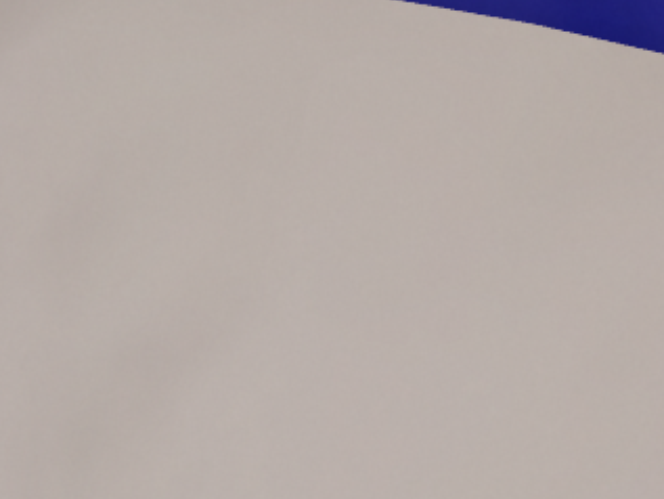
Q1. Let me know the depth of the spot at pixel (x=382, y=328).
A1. Approximately 74.3 centimeters.

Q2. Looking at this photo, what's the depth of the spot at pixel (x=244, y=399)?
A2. About 73.7 centimeters.

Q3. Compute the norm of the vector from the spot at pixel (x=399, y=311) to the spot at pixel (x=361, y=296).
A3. Estimated: 0.6 centimeters.

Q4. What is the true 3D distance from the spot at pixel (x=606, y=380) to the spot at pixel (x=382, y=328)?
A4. It's about 3.4 centimeters.

